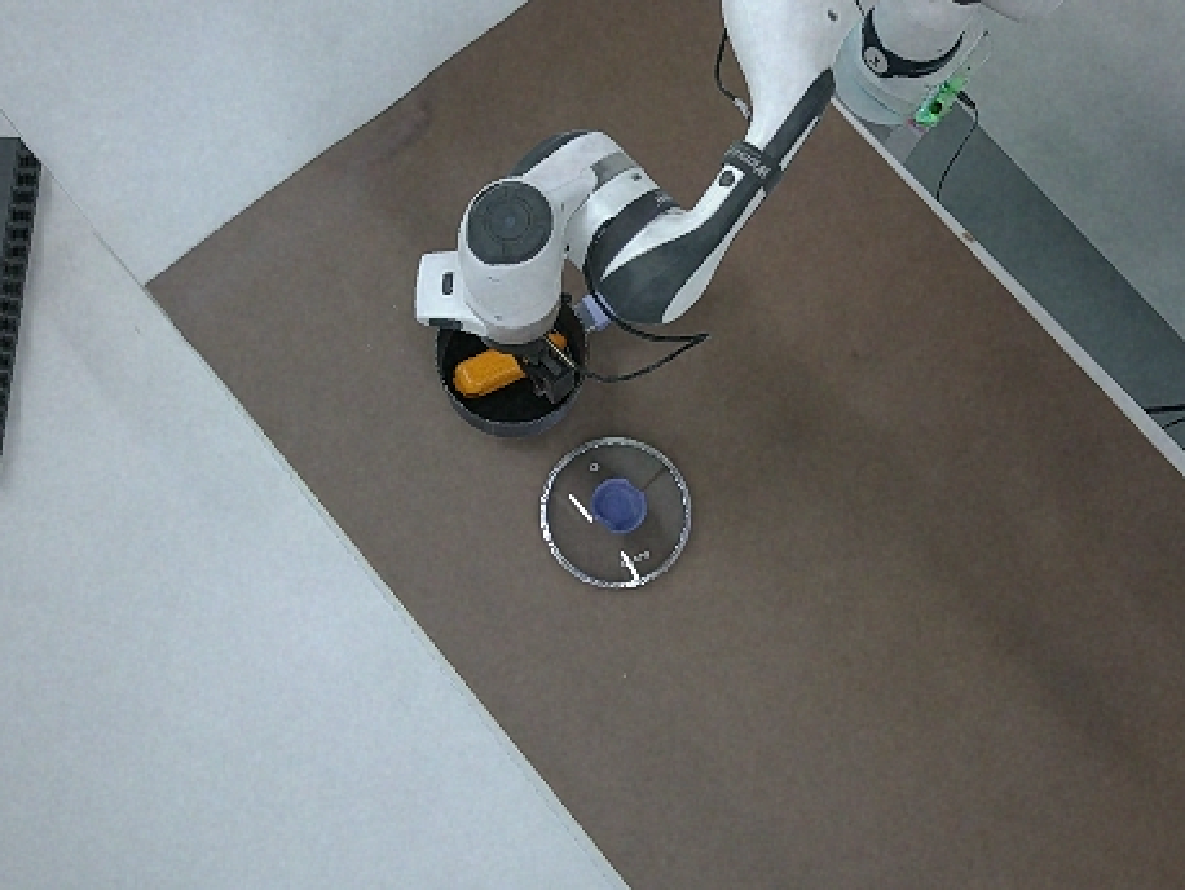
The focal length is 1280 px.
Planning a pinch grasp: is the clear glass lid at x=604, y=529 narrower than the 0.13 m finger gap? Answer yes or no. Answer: no
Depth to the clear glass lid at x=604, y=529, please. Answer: 1.44 m
